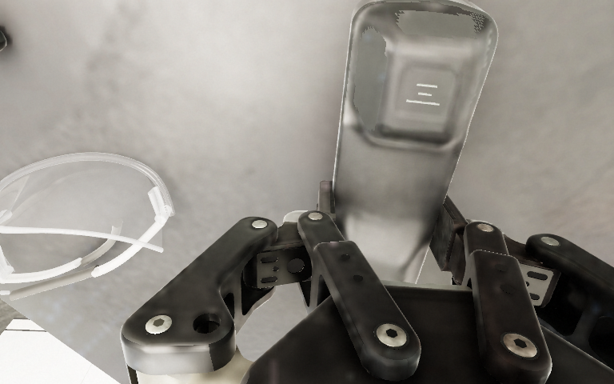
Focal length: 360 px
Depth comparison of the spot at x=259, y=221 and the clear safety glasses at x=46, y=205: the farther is the clear safety glasses at x=46, y=205.
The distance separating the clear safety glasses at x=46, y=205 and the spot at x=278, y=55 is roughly 12.9 centimeters.
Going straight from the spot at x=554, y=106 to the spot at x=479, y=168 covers 4.3 centimeters.
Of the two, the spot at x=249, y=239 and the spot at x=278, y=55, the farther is the spot at x=278, y=55.
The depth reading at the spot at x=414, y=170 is 13.5 centimeters.
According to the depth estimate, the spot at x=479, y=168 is 19.2 centimeters from the camera.
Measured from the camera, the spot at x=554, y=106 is 17.1 centimeters away.
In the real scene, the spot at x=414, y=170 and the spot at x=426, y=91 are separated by 3.3 centimeters, point to point.
